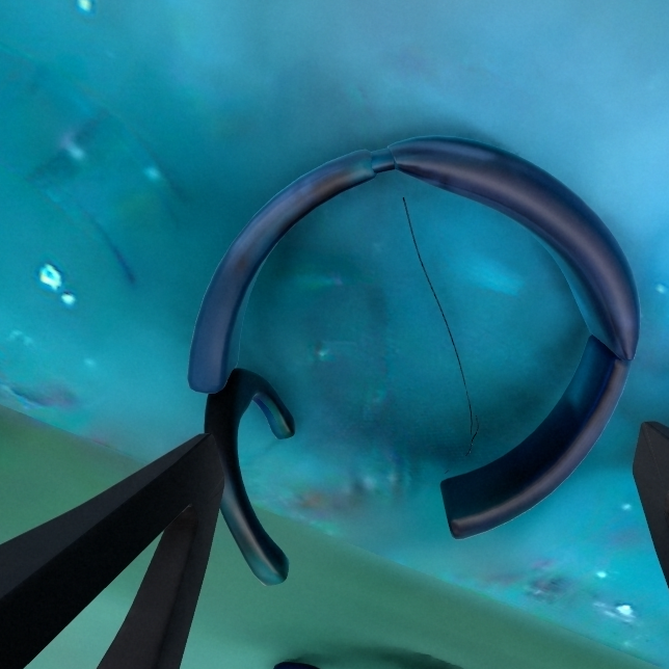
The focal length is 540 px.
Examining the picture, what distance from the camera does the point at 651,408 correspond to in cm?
23.6

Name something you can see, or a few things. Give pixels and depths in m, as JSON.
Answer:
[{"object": "dark blue open ring", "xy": [217, 323], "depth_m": 0.189}]

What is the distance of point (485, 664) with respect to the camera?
348mm

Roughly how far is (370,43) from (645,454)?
0.500 feet

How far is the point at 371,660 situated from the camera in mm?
356

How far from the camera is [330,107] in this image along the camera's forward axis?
0.191 metres

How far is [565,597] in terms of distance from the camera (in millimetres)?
305

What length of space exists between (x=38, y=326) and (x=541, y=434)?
0.220m

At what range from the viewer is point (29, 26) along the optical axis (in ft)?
0.628

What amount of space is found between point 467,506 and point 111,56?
0.210 m

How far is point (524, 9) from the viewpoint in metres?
0.167

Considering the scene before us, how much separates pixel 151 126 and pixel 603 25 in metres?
0.160

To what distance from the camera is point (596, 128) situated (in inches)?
7.14

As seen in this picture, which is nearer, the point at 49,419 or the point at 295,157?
the point at 295,157

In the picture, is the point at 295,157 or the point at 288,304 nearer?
the point at 295,157

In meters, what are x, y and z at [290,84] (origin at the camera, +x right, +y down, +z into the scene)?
(-0.014, -0.087, 0.189)

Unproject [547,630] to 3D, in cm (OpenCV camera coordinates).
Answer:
(13.3, 18.3, 32.6)
